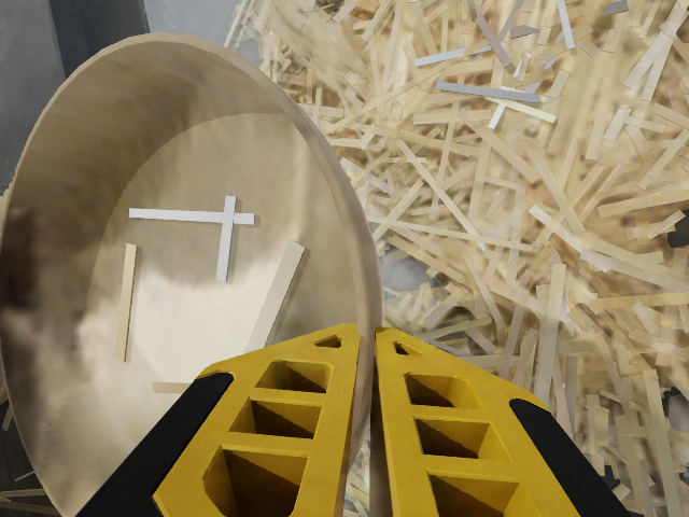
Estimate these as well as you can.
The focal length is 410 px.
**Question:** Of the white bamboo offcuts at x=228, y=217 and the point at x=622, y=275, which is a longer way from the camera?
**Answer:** the point at x=622, y=275

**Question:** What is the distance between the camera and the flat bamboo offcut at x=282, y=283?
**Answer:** about 12.7 cm

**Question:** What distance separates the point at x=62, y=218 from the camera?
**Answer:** about 16.9 cm

